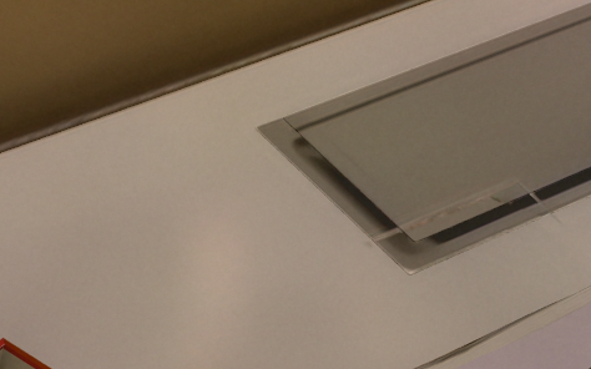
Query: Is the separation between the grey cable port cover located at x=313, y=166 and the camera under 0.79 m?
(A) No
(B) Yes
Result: (A)
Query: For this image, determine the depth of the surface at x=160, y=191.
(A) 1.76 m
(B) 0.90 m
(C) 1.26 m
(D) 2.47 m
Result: (A)
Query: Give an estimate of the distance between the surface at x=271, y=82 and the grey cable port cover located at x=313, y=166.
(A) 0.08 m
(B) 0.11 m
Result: (A)
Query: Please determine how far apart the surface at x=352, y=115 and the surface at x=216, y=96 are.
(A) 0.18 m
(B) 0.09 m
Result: (B)
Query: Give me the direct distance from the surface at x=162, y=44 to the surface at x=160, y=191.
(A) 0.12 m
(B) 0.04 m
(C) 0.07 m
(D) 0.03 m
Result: (A)
